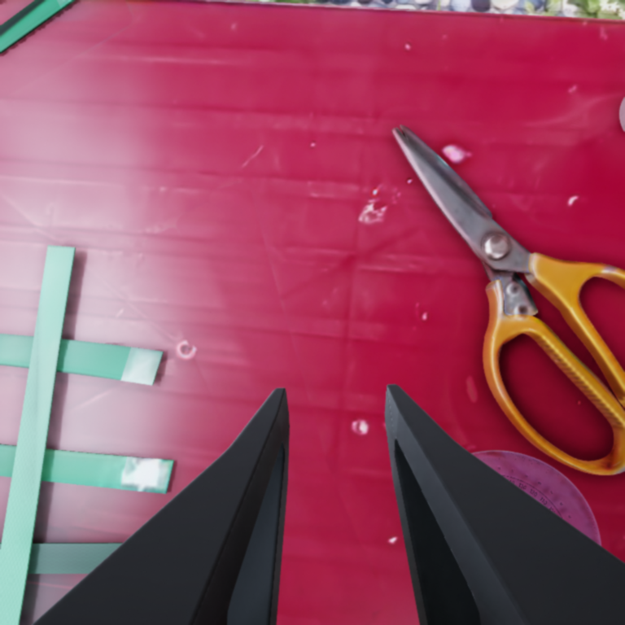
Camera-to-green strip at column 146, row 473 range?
About 19.9 centimeters.

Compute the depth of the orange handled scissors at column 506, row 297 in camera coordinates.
About 19.2 centimeters.

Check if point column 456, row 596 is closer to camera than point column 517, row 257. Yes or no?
Yes.

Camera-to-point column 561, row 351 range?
About 18.6 centimeters.

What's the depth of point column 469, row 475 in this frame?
About 6.1 centimeters.

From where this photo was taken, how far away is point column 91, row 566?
About 19.6 centimeters.

